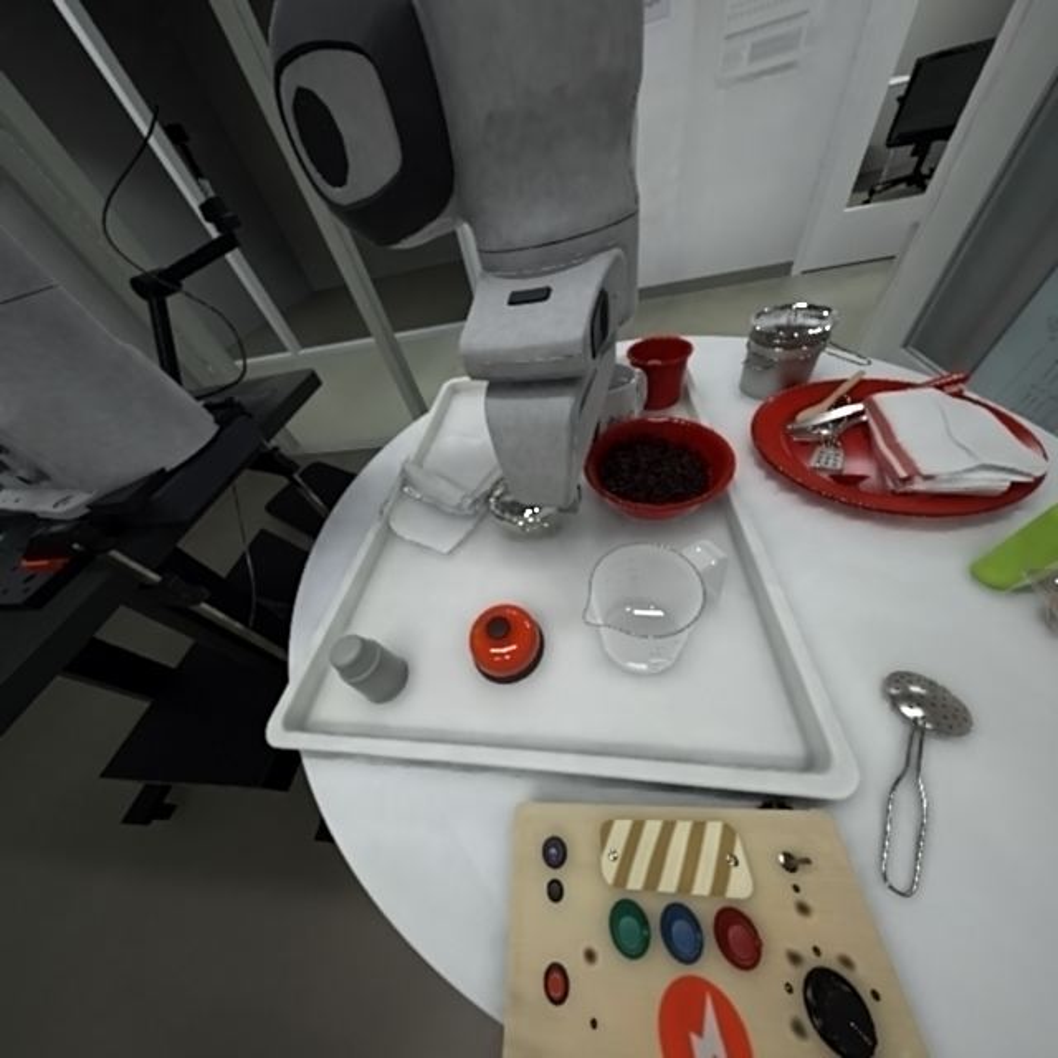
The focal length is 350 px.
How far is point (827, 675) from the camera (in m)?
0.284
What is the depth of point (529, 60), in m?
0.125
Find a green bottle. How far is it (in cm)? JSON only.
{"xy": [994, 571], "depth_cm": 29.4}
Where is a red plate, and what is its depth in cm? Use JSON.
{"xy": [857, 458], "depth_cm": 42.1}
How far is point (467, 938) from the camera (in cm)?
22.7
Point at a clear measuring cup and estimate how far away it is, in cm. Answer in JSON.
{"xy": [653, 599], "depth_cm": 33.2}
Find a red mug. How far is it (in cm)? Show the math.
Location: (660, 381)
Edges: (655, 337), (675, 404)
Apparent size = sqrt((675 - 655)^2 + (404 - 337)^2) = 70 px
Real size ≈ 10.9 cm
Depth = focal length * real size / apparent size = 350 * 10.9 / 70 = 54.5 cm
